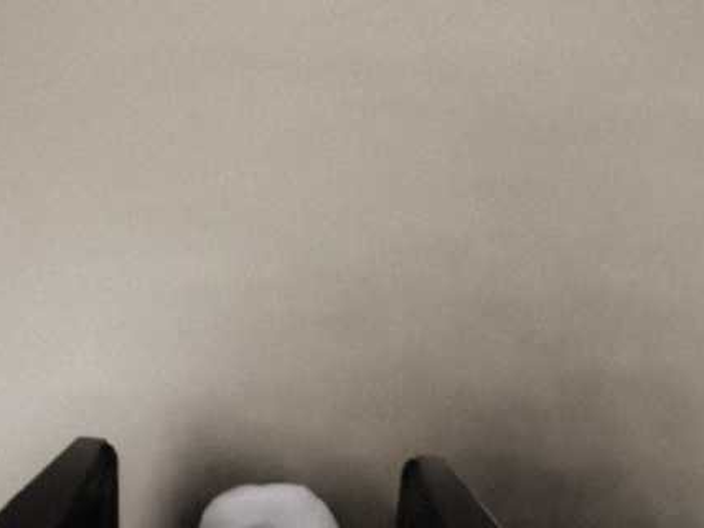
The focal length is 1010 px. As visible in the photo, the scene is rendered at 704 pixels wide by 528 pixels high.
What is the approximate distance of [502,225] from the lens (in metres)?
0.162

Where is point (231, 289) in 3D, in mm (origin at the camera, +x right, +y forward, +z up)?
(-18, 154, -4)

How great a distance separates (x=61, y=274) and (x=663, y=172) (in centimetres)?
9.7

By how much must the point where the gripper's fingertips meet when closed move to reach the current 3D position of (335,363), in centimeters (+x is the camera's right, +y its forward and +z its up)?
(0.9, 3.0, 1.5)

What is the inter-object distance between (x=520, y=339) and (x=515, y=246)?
15 millimetres

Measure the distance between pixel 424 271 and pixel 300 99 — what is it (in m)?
0.034

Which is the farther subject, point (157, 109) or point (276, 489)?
point (157, 109)

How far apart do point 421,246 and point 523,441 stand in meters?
0.034

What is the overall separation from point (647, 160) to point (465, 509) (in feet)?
0.275

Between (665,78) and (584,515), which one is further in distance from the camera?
(665,78)

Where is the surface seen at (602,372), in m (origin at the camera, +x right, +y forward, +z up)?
(0.039, 0.157, -0.017)

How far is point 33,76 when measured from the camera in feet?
0.523

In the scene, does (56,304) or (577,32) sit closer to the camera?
(56,304)

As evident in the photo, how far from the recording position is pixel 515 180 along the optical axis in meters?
0.164

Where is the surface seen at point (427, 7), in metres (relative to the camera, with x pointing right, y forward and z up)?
(0.013, 0.170, 0.043)

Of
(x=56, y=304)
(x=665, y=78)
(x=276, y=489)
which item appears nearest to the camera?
(x=276, y=489)

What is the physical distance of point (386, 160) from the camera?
0.532 ft

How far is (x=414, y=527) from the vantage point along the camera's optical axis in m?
0.104

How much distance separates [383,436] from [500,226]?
1.51 inches

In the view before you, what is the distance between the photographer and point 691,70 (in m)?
0.173

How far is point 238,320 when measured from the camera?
153 mm

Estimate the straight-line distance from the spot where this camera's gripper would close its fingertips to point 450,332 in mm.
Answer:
47

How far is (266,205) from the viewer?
0.519 feet

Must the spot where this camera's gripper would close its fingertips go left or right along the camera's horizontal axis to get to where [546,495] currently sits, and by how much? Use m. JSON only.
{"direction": "right", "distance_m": 0.040}

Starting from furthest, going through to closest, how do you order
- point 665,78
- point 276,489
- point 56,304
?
point 665,78, point 56,304, point 276,489

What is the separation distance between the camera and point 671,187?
16.6 centimetres
